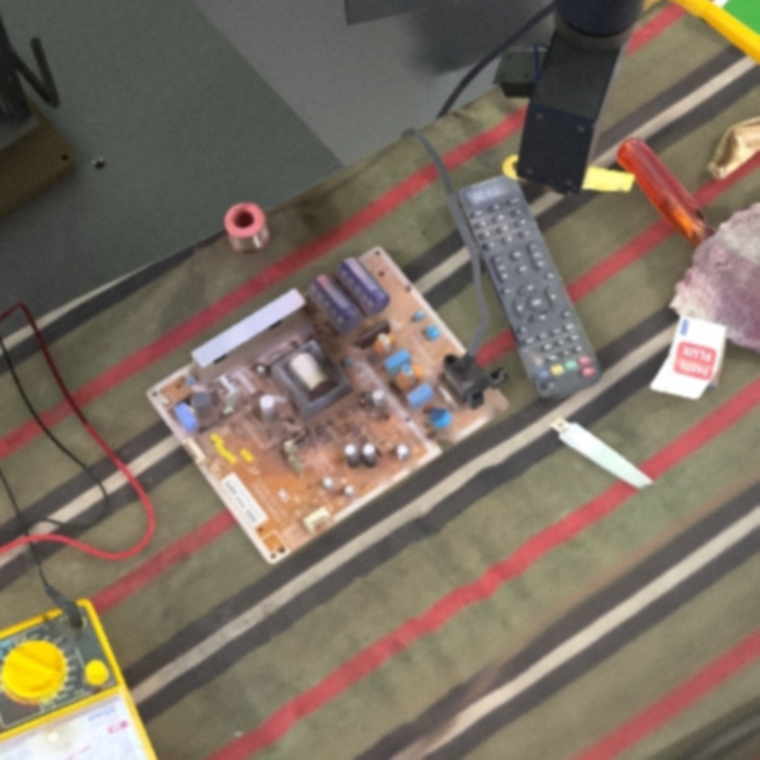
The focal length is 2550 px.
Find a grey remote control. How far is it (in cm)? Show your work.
Pixel: (513, 232)
Opposite edges: (497, 299), (558, 274)
Size in pixels = sqrt((558 - 497)^2 + (299 - 274)^2) = 66 px
Real size ≈ 4.5 cm
Depth = focal length * real size / size in pixels = 2550 * 4.5 / 66 = 173.9 cm
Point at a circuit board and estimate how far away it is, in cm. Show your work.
Pixel: (372, 368)
Opposite edges: (205, 477), (441, 319)
Size in pixels = sqrt((441 - 205)^2 + (477 - 319)^2) = 284 px
Real size ≈ 19.7 cm
Depth = focal length * real size / size in pixels = 2550 * 19.7 / 284 = 176.9 cm
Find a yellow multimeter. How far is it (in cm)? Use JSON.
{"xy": [75, 680], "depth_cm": 161.2}
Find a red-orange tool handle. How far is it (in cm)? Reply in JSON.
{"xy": [670, 208], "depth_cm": 175.6}
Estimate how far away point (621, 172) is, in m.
1.717
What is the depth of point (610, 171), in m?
1.719
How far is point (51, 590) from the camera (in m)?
1.635
